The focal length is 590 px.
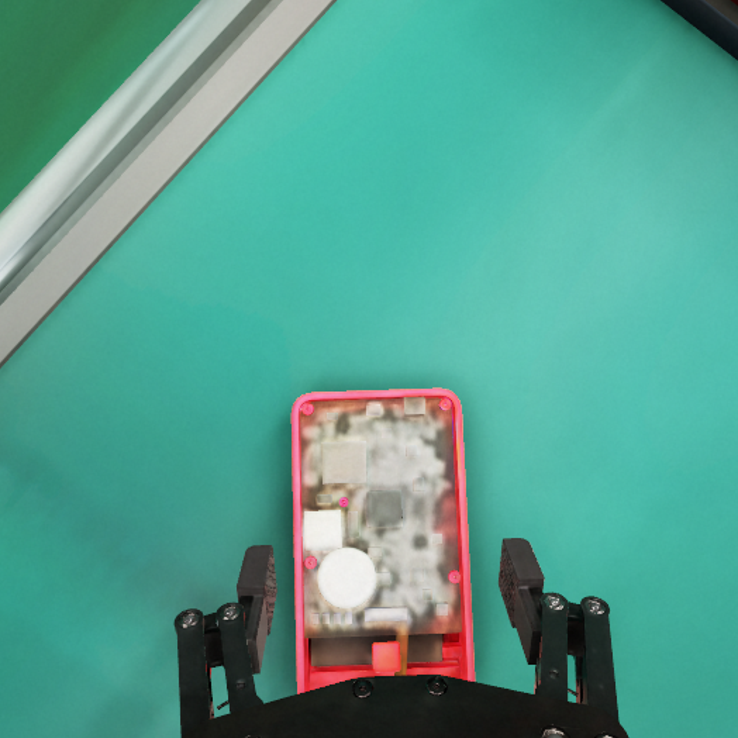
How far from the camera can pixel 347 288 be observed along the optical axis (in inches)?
9.19

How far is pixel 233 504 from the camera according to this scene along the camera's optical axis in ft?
0.731

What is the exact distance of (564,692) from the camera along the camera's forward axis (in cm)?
12.8

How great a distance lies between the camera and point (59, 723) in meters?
0.213

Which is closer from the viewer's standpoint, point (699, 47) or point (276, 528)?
point (276, 528)

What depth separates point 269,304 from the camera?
23.2 cm

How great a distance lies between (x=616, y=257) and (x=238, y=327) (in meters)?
0.153

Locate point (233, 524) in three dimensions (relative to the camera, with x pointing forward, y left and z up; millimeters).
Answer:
(222, 51, -59)

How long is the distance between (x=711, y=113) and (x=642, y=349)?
104 mm

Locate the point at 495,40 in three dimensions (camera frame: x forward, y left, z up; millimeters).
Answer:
(247, -52, 135)

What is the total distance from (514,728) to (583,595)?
0.117m

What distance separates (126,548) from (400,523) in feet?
0.340

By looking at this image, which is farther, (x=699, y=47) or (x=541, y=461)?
(x=699, y=47)

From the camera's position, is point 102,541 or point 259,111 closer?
point 102,541

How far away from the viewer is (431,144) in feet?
0.790

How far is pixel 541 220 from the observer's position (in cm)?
23.8

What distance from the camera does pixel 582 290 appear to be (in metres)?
0.234
